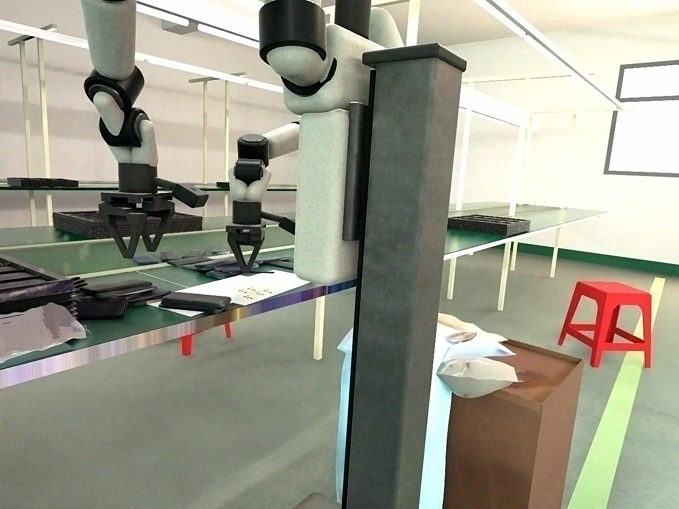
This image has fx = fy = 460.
Between the black housing located at (182, 299) and the plastic wrap located at (56, 330), the one closer to the camera is the plastic wrap.
The scene depth at the surface at (293, 448) is 174.1 cm.
From the viewpoint of this photo, the black tray located at (57, 281) is 65.8 cm away.
